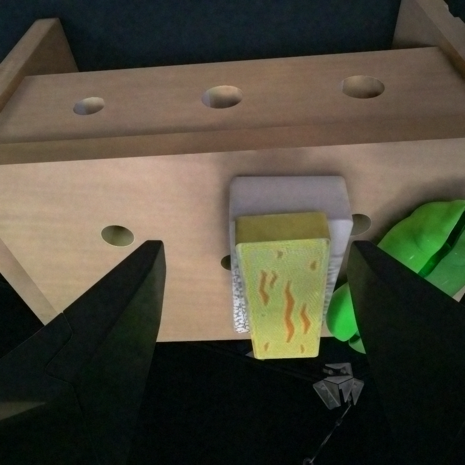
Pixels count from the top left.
How far must the jaws travel forward to reach the level of the yellow sushi topping? No need to be exact.
Answer: 1cm more.
Given the gripper's current pointing direction, how far ahead of the fingertips is the spot at x=54, y=255? No need to be exact.
Answer: Estimated 5cm.
Tell me the sideways offset of the spot at x=413, y=219 relative to the end effector. No need to be exact.
Answer: Looks like 6cm to the right.
From the fingertips, how far forward (along the gripper axis) is the spot at x=122, y=7? No need to be exact.
Answer: Roughly 16cm.
So how far away from us is the spot at x=413, y=219 in this picture? No need to be exact.
Answer: Around 14cm.
My fingers vs the spot at x=122, y=7: how far apart, left to right? No need to be exact.
Answer: 6cm to the left to line up with the spot at x=122, y=7.
